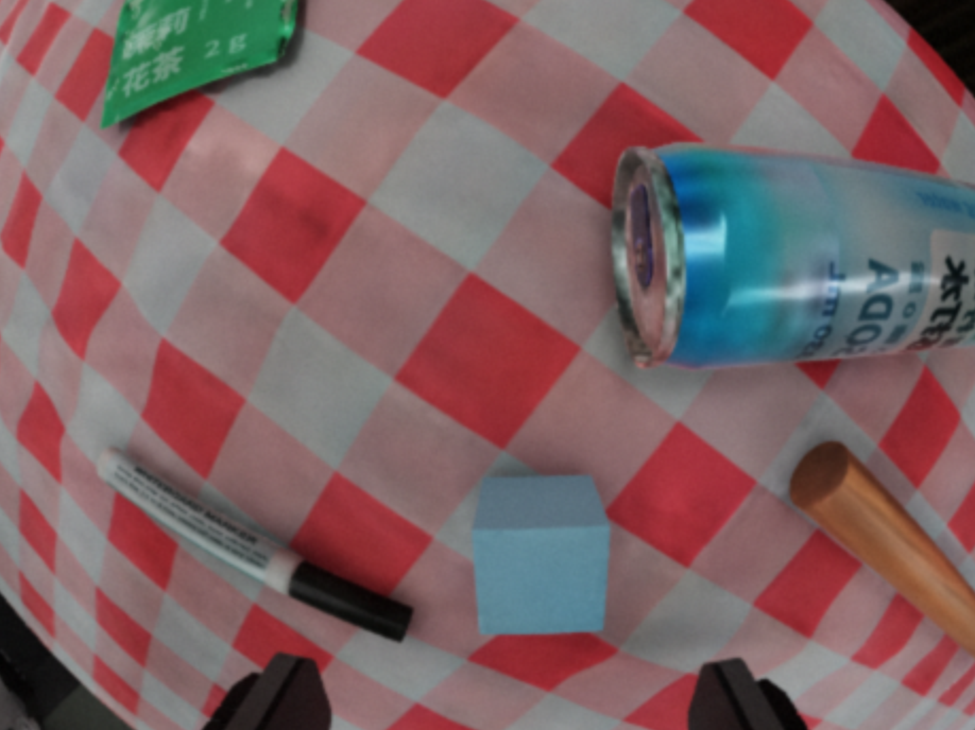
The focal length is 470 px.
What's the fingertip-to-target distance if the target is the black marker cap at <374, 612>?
84 mm
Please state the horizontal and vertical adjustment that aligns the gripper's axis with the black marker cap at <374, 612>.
Left by 48 mm, down by 29 mm
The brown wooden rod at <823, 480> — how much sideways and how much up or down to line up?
Right by 103 mm, up by 18 mm
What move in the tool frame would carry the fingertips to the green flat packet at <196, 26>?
Left by 122 mm, up by 187 mm, forward by 67 mm
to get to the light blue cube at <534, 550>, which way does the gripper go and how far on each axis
Right by 6 mm, up by 12 mm, forward by 40 mm
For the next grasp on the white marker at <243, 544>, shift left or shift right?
Left
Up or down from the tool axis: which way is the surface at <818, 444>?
Up
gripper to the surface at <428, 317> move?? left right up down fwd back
Left by 25 mm, up by 70 mm, forward by 74 mm
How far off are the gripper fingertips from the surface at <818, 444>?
135 mm
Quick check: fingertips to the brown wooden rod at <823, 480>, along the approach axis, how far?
60 mm
